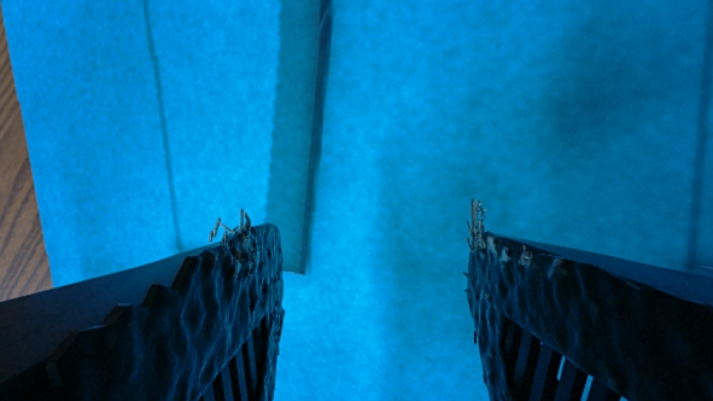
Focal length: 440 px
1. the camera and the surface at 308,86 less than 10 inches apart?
Yes
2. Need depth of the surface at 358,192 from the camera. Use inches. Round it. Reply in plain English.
5 inches or so.
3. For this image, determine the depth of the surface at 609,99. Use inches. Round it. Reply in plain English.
4 inches from the camera.
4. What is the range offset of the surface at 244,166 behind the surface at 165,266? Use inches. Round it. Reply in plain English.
Estimated 4 inches.
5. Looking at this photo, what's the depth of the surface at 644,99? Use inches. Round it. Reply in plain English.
It's about 4 inches away.
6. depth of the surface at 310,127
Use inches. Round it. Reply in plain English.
5 inches, roughly.
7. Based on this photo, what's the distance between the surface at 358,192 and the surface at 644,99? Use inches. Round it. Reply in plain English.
3 inches
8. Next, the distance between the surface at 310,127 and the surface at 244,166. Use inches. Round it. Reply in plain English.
roughly 1 inch
